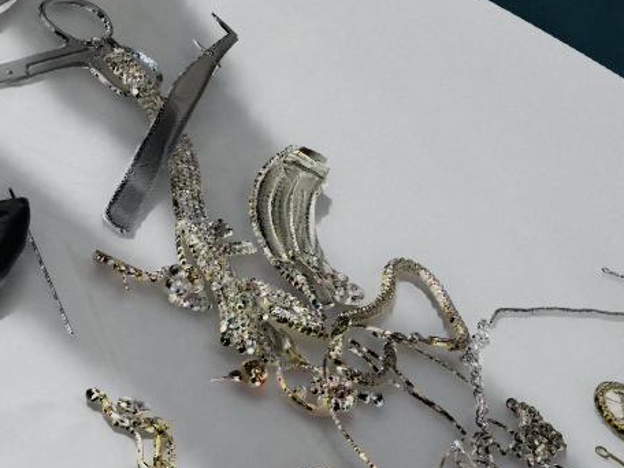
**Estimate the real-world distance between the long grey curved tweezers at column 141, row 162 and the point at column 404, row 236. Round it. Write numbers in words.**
ten centimetres

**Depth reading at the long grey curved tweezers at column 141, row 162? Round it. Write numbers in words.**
one hundred twenty-seven centimetres

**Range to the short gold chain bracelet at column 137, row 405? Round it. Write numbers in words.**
one hundred seventeen centimetres

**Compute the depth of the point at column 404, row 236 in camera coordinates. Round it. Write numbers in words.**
one hundred thirty-two centimetres

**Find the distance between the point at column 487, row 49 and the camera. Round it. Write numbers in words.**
one hundred forty-four centimetres

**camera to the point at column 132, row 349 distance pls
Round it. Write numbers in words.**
one hundred twenty centimetres

